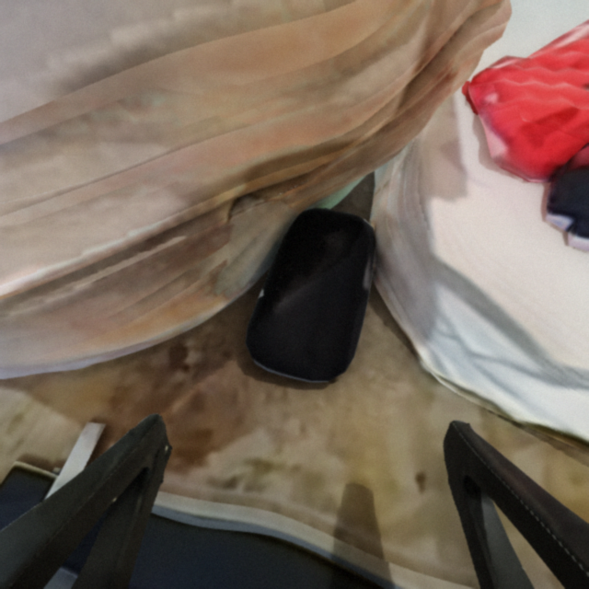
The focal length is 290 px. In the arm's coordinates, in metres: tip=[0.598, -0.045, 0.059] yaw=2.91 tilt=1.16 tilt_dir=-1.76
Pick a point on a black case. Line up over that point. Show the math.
Black case: pixel (311, 299)
Where the gripper would land: (313, 454)
Error right in the image ≈ 0.002 m
Error up in the image ≈ 0.071 m
Image right, in the arm's axes = (cos(yaw), sin(yaw)) = (cos(2.91), sin(2.91)) = (-0.973, 0.230)
Image up, in the arm's axes = (-sin(yaw), cos(yaw)) = (-0.230, -0.973)
Move = error right × image right + error up × image up = 0.002 × (-0.973, 0.230) + 0.071 × (-0.230, -0.973) = (-0.018, -0.069) m
Target = tip + move = (0.598, -0.045) + (-0.018, -0.069) = (0.580, -0.114) m
Distance to move = √((-0.018)² + (-0.069)²) = 0.071 m
Lined up before moving (within 0.02 m)? 0.071 ≥ 0.02, so no
